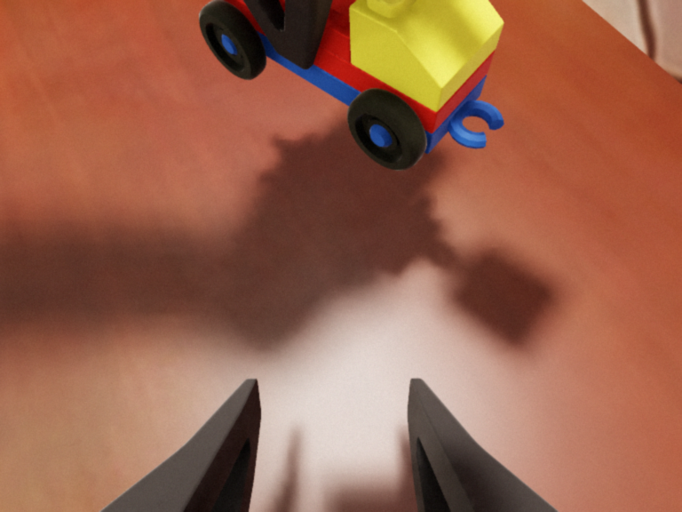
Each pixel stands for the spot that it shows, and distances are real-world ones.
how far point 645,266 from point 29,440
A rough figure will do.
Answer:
about 12 inches
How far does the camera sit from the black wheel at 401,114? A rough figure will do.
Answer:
about 5 inches
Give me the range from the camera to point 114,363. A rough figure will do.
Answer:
about 8 inches
